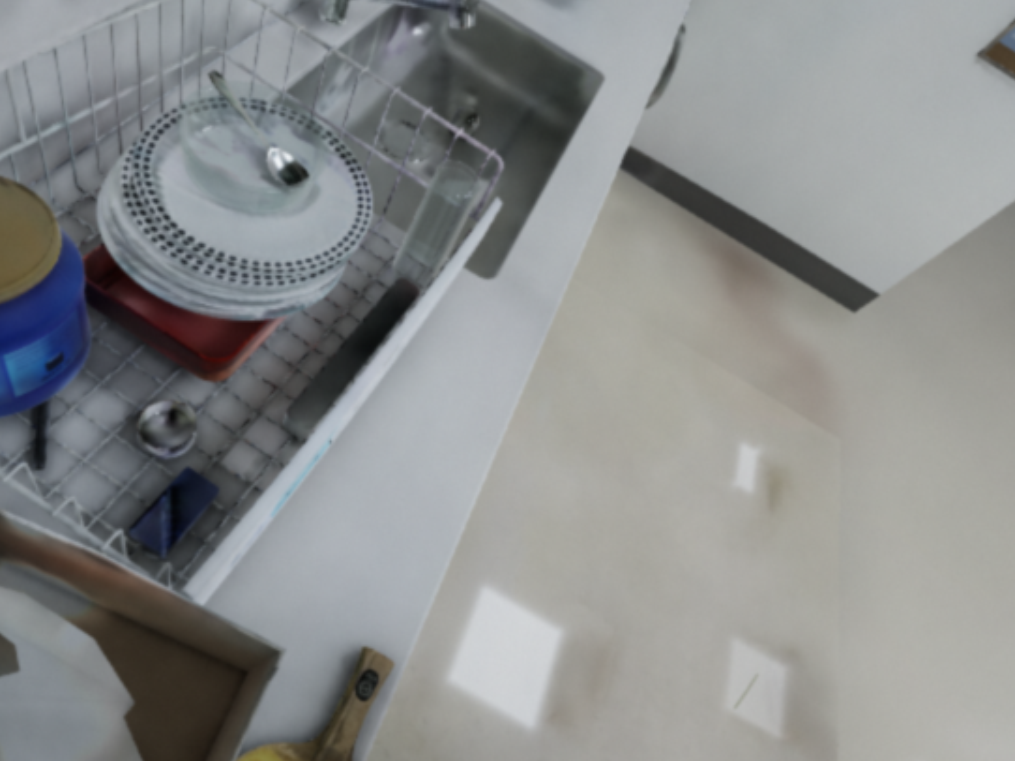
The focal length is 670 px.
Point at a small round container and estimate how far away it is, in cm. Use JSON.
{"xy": [165, 420], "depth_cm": 65.8}
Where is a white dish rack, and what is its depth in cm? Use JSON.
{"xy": [214, 567], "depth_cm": 48.8}
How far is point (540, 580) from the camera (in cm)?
166.8
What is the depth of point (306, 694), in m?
0.58
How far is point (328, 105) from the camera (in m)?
1.22
